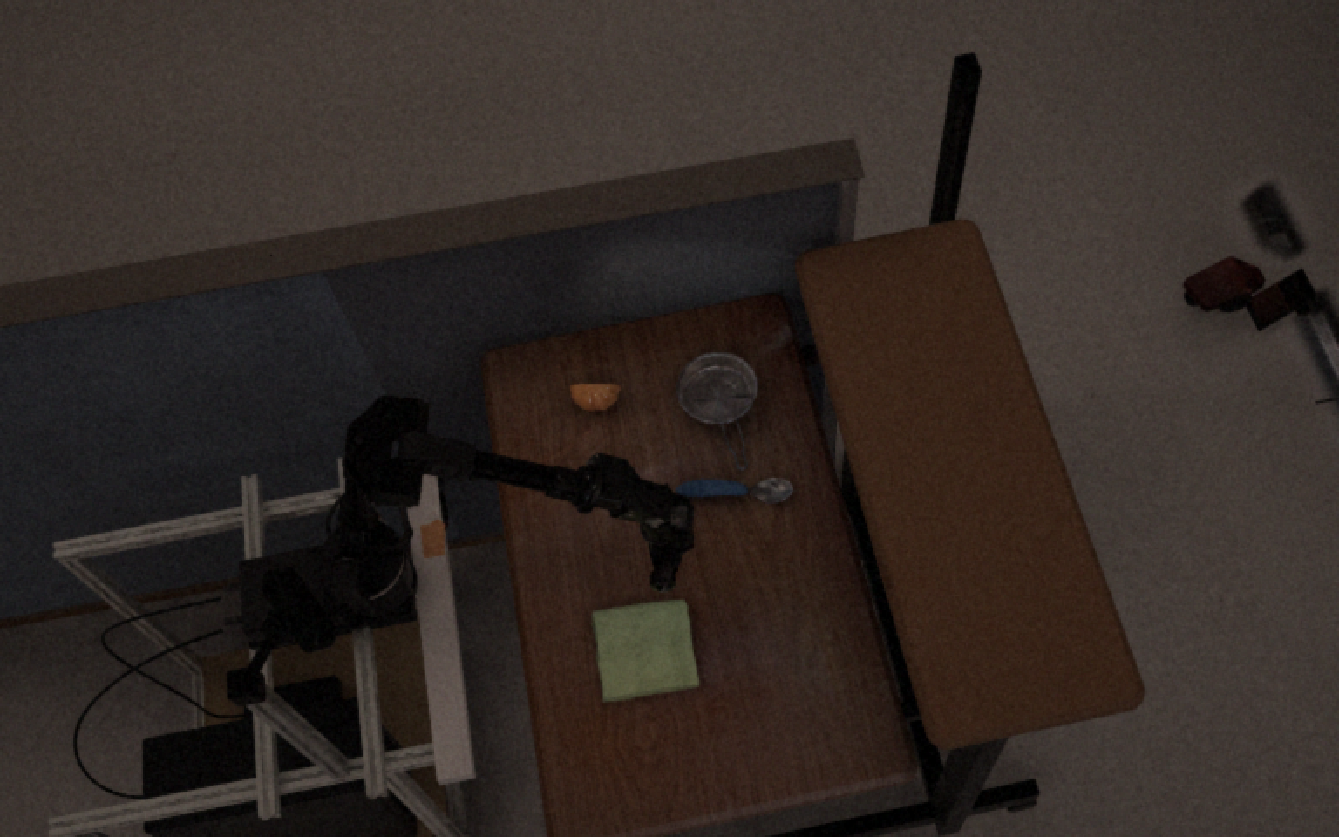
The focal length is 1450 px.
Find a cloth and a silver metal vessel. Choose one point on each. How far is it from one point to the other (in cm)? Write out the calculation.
Cloth: pixel (626, 644), depth: about 165.3 cm
Silver metal vessel: pixel (722, 384), depth: about 180.3 cm
Difference in the image plane: about 32.1 cm
Depth difference = 180.3 - 165.3 = 15.0 cm
Straight-line distance = sqrt(difference in the image plane^2 + depth difference^2) = sqrt(32.1^2 + 15.0^2) = 35.4 cm
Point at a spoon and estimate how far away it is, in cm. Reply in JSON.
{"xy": [776, 487], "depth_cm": 173.2}
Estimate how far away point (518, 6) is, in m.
2.95
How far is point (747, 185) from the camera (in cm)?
166.9
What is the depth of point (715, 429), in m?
1.77
